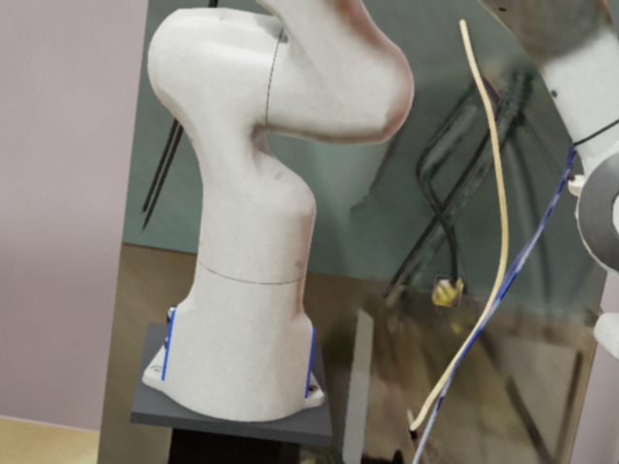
how far the surface at (311, 333) from the beige cable at pixel (481, 86)
[a] 2.2 meters [b] 0.8 meters [c] 0.5 meters [d] 1.3 meters
Answer: [c] 0.5 meters
how about the beige cable at pixel (481, 86), is it farther than 0.7 meters from the camera
[a] No [b] Yes
Answer: [b] Yes
How far back from the lens is the surface at (134, 416)?
[a] 1.3 meters [b] 0.6 meters
Answer: [a] 1.3 meters
In this picture, how far from the camera is the surface at (311, 333)?
[a] 1.3 meters [b] 2.5 meters
Answer: [a] 1.3 meters
What's the depth to the surface at (183, 313)?
[a] 2.4 meters [b] 1.3 meters [c] 0.7 meters [d] 0.4 meters
Answer: [b] 1.3 meters
please estimate depth for the surface at (409, 77)
[a] 1.2 meters [b] 2.6 meters [c] 1.8 meters
Answer: [a] 1.2 meters
